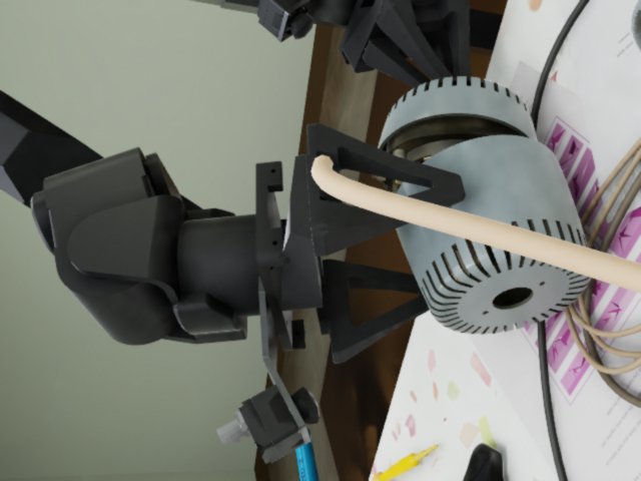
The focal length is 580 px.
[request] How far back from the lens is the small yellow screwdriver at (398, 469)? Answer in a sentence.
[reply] The distance between the lens and the small yellow screwdriver at (398, 469) is 527 millimeters.
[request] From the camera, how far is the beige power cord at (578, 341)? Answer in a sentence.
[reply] Seen from the camera, the beige power cord at (578, 341) lies at a depth of 317 millimeters.
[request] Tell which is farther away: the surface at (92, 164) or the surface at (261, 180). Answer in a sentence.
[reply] Measured from the camera, the farther of the surface at (92, 164) and the surface at (261, 180) is the surface at (92, 164).
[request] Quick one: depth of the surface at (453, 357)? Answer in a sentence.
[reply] In camera coordinates, the surface at (453, 357) has a depth of 468 millimeters.
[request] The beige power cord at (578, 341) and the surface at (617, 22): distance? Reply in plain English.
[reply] Straight-line distance, the beige power cord at (578, 341) to the surface at (617, 22): 174 millimeters.
